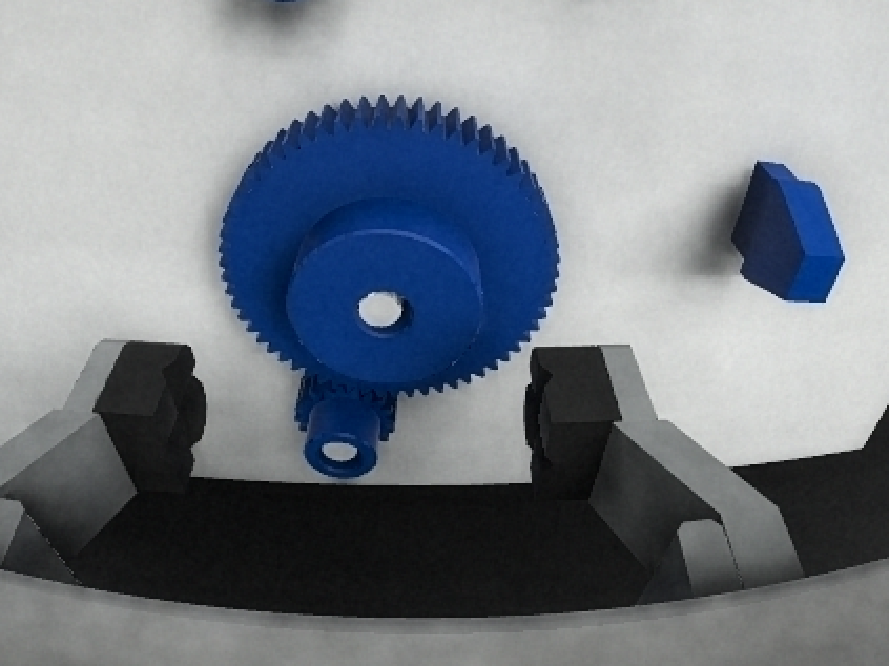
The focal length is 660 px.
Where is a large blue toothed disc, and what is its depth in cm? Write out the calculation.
Position in the image: (421, 185)
Edge pixels: (222, 267), (554, 225)
Size in the image = √((554 − 222)² + (267 − 225)²) = 335 px
Physical size ≈ 6.0 cm
Distance = focal length × physical size ÷ size in the image = 660 × 6.0 ÷ 335 = 11.8 cm
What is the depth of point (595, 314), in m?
0.136
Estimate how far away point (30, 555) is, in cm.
6.3
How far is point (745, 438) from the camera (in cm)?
16.0
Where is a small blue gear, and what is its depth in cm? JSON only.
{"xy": [364, 414], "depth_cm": 13.3}
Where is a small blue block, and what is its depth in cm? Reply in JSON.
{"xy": [797, 221], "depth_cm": 9.9}
